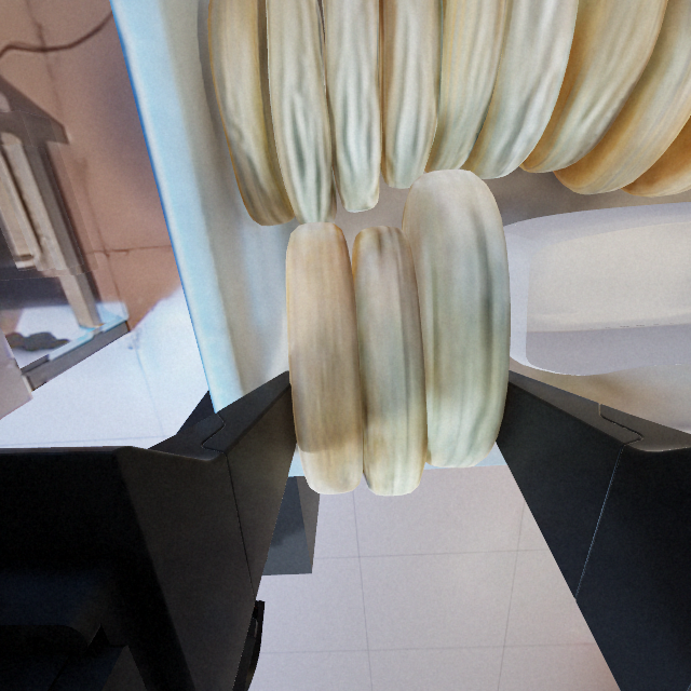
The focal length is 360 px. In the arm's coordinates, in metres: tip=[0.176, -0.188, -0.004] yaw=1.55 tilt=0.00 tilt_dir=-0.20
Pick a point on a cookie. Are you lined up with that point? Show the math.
Cookie: pixel (347, 24)
Spot straight below the gripper: (374, 313)
Error right in the image ≈ -0.009 m
Error up in the image ≈ 0.112 m
Image right, in the arm's axes = (cos(yaw), sin(yaw)) = (cos(1.55), sin(1.55)) = (0.021, 1.000)
Image up, in the arm's axes = (-sin(yaw), cos(yaw)) = (-1.000, 0.021)
Move = error right * image right + error up * image up = -0.009 * (0.021, 1.000) + 0.112 * (-1.000, 0.021) = (-0.112, -0.007) m
Target = tip + move = (0.176, -0.188) + (-0.112, -0.007) = (0.064, -0.195) m
Length of the move = sqrt((-0.112)^2 + (-0.007)^2) = 0.112 m
Lined up (within 0.02 m)? 0.112 >= 0.02, so no
